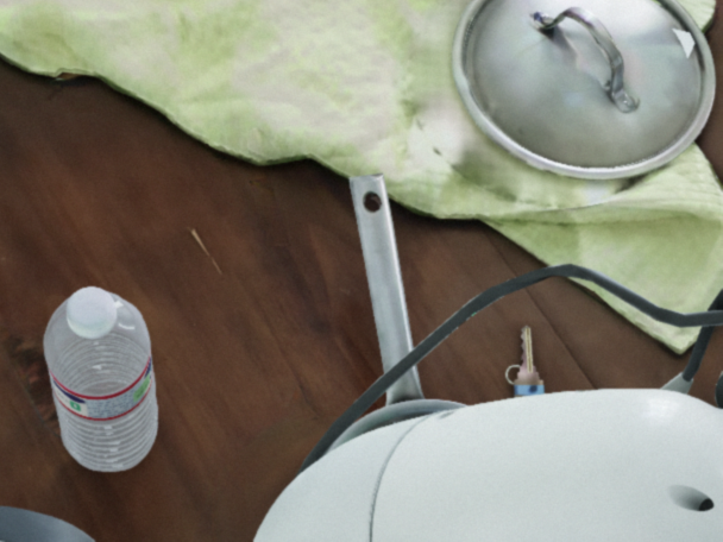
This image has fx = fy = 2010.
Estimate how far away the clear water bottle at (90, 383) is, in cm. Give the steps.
Physical size: about 6.3 cm
Edge pixels: (52, 390), (154, 374)
Apparent size = sqrt((154 - 52)^2 + (390 - 374)^2) = 103 px
Distance from the camera = focal length * physical size / apparent size = 2010 * 6.3 / 103 = 122.9 cm
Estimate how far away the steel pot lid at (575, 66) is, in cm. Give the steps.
Physical size: about 19.4 cm
Edge pixels: (456, 27), (709, 111)
Apparent size = sqrt((709 - 456)^2 + (111 - 27)^2) = 267 px
Distance from the camera = focal length * physical size / apparent size = 2010 * 19.4 / 267 = 146.0 cm
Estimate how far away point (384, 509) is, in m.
0.654
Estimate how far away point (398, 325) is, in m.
1.286
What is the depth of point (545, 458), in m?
0.622
